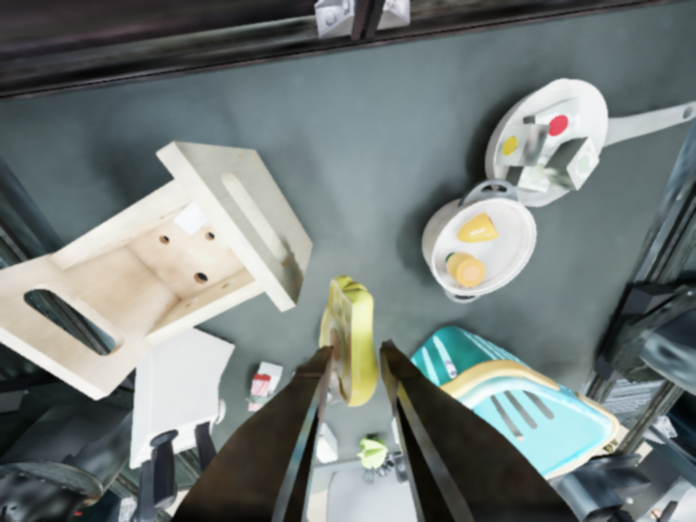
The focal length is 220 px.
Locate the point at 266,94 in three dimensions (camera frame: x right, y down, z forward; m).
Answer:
(-0.081, -0.166, 0.220)

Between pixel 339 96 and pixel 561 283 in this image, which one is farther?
pixel 561 283

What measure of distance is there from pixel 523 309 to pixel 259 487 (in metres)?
0.437

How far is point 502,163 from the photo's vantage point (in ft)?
0.794

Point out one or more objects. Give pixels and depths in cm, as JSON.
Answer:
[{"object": "wooden toolbox", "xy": [245, 246], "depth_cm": 14.4}, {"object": "white toy frying pan", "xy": [593, 120], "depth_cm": 23.0}, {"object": "blue basket", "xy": [551, 457], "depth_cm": 32.6}]

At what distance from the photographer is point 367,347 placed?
0.334 ft

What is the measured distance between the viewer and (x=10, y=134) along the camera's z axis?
21.9 centimetres

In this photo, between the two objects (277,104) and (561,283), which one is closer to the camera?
(277,104)

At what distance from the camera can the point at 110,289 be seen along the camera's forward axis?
227 millimetres

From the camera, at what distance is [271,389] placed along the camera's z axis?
0.366 meters

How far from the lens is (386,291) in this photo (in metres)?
0.328

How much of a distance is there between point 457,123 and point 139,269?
1.320 ft

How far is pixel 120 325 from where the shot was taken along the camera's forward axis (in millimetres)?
221

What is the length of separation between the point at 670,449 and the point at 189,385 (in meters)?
1.018

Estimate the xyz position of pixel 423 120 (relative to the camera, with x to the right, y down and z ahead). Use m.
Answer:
(0.082, -0.152, 0.238)

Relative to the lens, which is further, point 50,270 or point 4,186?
point 4,186

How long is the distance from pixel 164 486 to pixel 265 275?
224 mm

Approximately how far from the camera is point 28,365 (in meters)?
0.341
